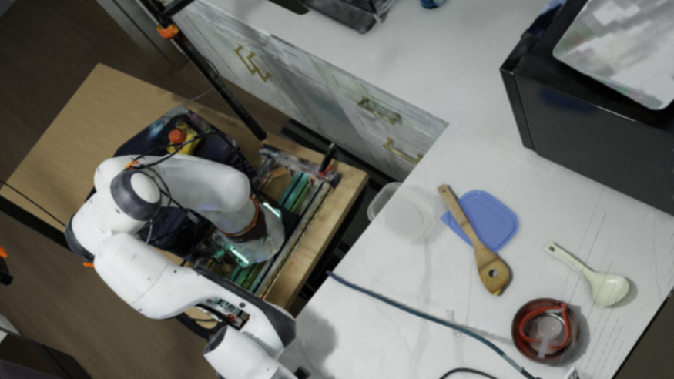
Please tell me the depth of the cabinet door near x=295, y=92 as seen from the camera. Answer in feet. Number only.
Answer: 8.6
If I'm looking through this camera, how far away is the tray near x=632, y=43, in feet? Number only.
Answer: 4.1
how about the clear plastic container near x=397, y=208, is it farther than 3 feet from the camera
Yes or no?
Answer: yes
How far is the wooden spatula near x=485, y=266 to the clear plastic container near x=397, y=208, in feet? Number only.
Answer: 0.9
